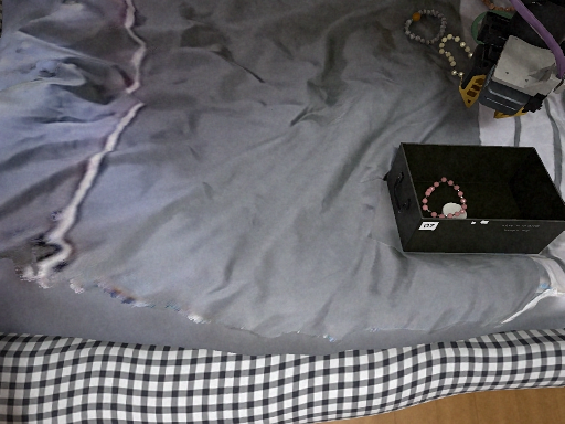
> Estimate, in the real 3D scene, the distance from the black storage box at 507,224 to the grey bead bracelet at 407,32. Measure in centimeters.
35.9
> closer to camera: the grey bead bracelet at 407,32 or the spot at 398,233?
spot at 398,233
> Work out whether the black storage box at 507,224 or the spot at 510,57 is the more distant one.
black storage box at 507,224
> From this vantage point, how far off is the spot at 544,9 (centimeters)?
42.3
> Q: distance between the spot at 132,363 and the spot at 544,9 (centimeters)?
57.3
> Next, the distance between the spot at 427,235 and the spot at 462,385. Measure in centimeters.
18.5
